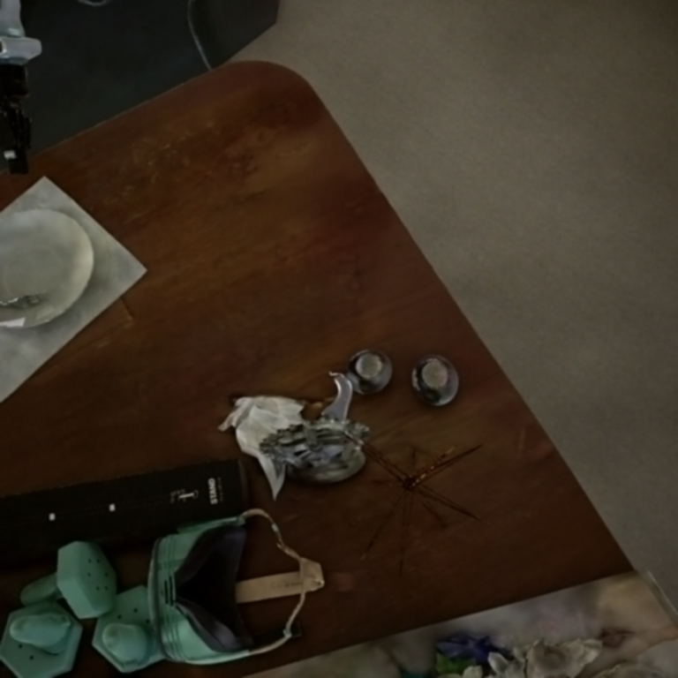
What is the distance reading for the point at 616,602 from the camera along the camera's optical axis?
1266 millimetres

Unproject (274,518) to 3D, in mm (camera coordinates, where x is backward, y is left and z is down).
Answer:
(-1351, 96, 264)

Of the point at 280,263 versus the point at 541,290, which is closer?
the point at 280,263

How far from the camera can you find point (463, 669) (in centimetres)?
123.2

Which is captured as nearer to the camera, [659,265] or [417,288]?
[417,288]

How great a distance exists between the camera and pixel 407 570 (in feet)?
4.285

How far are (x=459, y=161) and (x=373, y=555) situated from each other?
1.456 m

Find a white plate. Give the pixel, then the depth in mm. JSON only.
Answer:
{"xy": [46, 259], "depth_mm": 1548}

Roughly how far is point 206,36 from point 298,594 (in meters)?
1.945

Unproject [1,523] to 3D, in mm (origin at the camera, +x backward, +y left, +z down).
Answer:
(-1313, 483, 263)

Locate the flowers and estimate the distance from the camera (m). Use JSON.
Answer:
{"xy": [564, 664], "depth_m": 1.166}

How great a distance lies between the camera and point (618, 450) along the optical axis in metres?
2.156

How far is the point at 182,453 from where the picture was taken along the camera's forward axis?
55.21 inches

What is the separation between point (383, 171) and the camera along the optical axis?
98.88 inches

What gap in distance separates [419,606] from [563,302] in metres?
1.221

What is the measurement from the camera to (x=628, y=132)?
2.503 m

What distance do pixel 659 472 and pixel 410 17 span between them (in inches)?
58.75

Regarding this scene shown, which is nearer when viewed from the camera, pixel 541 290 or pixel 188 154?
pixel 188 154

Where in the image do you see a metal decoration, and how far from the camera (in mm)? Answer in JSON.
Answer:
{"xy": [344, 462], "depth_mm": 1349}

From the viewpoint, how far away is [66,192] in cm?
160.8
